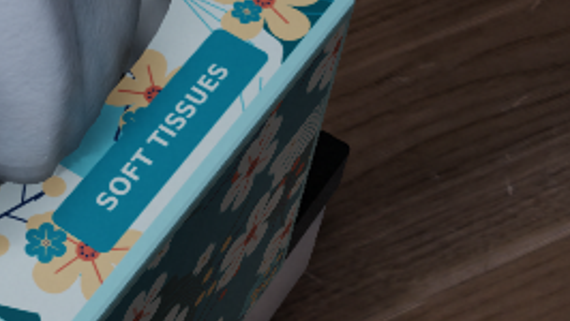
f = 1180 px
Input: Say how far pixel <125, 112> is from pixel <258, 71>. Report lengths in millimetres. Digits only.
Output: 30
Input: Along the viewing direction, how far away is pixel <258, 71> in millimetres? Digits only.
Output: 251
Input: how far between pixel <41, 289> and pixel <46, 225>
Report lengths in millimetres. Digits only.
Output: 14
